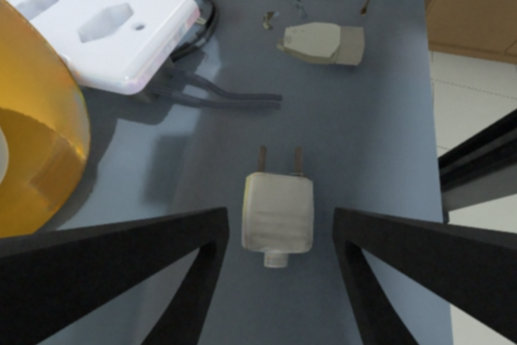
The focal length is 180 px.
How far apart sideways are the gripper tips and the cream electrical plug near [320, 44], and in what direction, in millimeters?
It comes to 28 mm to the right.

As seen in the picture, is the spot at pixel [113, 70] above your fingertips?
Yes.

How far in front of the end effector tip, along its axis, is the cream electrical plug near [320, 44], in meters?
0.081 m.

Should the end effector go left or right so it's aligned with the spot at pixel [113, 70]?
Left.

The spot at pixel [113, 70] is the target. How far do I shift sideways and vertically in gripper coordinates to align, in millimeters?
Shift 76 mm to the left and 63 mm up.

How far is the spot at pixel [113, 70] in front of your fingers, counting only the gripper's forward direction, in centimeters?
The spot at pixel [113, 70] is 2.4 cm ahead.

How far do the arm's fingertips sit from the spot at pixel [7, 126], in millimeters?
Looks like 133 mm.

